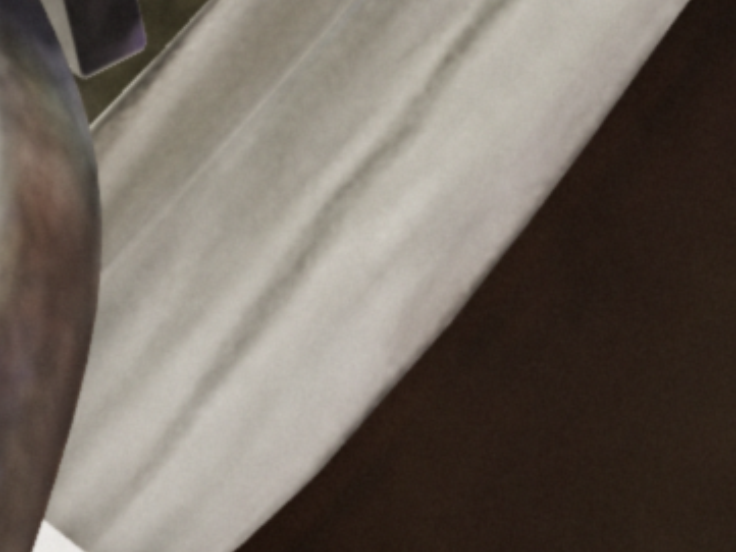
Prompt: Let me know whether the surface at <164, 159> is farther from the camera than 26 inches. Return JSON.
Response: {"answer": false}

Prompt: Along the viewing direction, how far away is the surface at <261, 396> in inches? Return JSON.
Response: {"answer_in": 20.3}

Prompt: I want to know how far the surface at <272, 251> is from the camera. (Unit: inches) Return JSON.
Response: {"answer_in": 19.9}

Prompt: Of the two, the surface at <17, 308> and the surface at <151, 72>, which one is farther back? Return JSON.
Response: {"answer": "surface at <151, 72>"}

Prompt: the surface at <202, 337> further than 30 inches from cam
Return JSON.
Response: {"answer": false}

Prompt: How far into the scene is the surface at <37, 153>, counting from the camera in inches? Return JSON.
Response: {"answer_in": 8.2}

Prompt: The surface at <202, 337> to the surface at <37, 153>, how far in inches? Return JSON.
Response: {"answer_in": 11.6}

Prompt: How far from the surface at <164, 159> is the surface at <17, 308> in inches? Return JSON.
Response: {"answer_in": 11.5}

